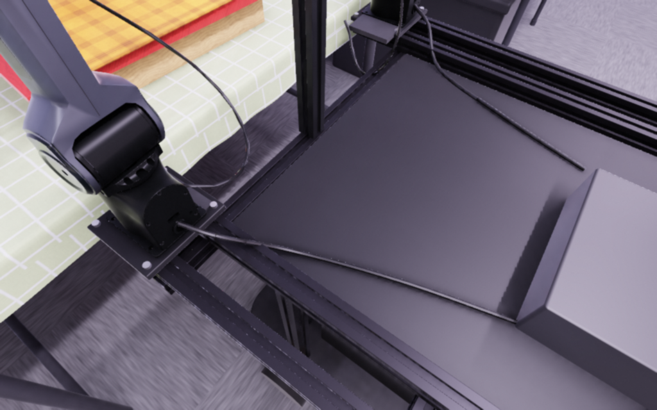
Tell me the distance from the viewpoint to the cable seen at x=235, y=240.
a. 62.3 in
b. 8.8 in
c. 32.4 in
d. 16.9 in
d. 16.9 in
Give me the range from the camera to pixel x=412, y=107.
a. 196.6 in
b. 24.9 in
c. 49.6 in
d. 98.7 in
b. 24.9 in
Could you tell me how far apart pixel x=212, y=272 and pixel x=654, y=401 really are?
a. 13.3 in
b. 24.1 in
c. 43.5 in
c. 43.5 in
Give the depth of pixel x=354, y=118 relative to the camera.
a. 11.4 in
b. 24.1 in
b. 24.1 in
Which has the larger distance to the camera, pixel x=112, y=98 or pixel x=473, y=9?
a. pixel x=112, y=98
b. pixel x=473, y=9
b. pixel x=473, y=9
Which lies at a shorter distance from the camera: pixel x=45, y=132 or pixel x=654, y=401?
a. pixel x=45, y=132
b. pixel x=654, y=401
a. pixel x=45, y=132
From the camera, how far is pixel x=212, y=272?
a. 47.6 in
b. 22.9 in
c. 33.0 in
a. 47.6 in
